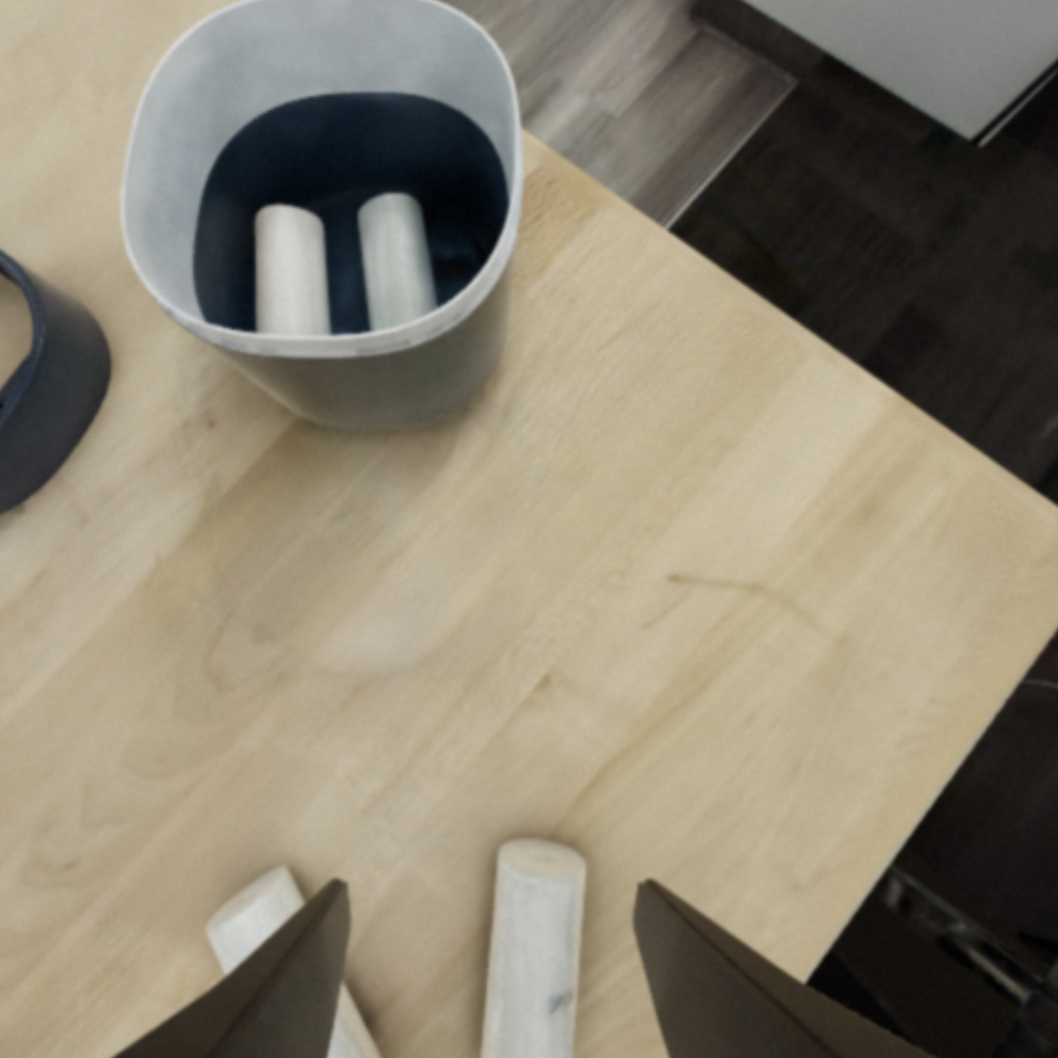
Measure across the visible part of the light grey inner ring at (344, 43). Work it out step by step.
Real size: about 13.6 cm
Edge pixels: (122, 172), (522, 172)
Size in pixels = 522 - 122 = 400 px
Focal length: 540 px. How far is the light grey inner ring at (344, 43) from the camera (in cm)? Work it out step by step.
Depth = focal length * real size / size in pixels = 540 * 13.6 / 400 = 18.4 cm
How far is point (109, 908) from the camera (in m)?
0.23
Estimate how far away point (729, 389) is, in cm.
25.9
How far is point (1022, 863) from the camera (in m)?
0.94
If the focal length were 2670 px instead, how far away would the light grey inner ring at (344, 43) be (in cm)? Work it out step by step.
Depth = focal length * real size / size in pixels = 2670 * 13.6 / 400 = 90.8 cm
